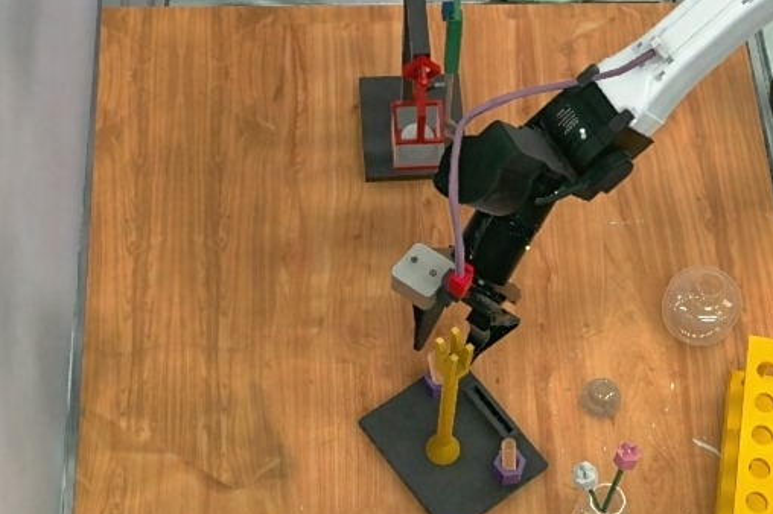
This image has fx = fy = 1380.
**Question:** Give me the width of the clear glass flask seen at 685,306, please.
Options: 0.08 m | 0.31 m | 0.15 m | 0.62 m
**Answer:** 0.08 m

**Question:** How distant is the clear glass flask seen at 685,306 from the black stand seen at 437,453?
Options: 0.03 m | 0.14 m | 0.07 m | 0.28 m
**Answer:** 0.28 m

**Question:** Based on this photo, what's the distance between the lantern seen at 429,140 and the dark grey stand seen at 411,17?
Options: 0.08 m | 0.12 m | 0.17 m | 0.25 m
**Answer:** 0.12 m

